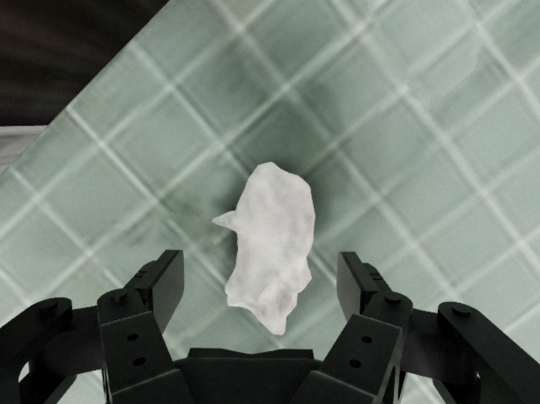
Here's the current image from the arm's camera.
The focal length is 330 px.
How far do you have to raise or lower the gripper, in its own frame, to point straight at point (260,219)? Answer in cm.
up 2.1cm

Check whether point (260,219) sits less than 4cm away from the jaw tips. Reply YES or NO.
YES

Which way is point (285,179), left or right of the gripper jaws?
right

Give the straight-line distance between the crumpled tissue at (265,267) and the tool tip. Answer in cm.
~0.8cm

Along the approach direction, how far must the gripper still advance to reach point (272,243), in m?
~0.008m

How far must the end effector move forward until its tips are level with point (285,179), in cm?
~1.0cm

